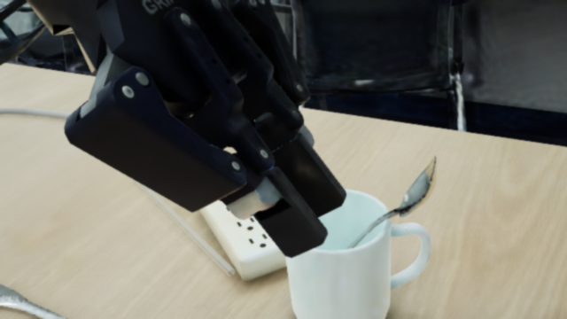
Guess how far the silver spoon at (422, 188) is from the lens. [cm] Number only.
39.7
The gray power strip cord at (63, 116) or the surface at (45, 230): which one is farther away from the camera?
gray power strip cord at (63, 116)
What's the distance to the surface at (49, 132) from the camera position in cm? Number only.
80.9
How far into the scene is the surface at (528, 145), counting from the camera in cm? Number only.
66.3
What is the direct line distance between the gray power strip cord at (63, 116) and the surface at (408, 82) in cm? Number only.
93.8
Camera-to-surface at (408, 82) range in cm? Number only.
152.0
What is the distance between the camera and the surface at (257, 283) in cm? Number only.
50.8
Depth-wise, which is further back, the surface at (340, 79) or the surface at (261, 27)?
surface at (340, 79)
